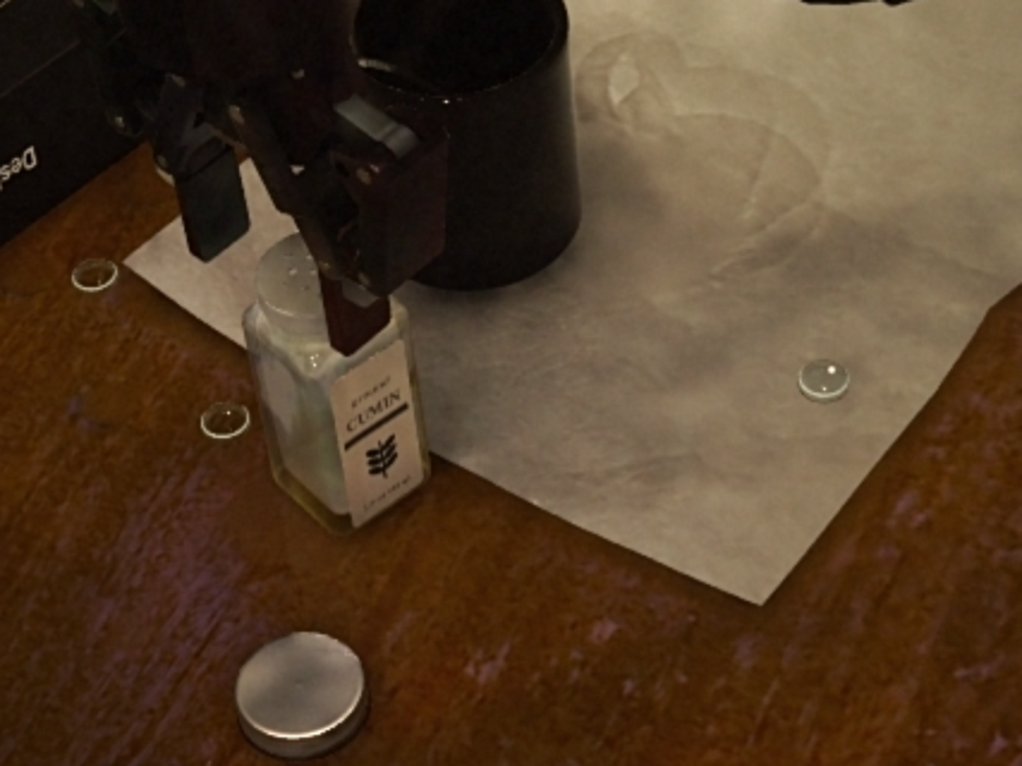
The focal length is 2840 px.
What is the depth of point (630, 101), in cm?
110.9
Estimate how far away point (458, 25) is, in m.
1.049
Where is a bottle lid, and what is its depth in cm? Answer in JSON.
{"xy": [288, 692], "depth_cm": 90.7}
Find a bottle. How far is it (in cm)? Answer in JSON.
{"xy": [326, 410], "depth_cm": 92.0}
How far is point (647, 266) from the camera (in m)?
1.044
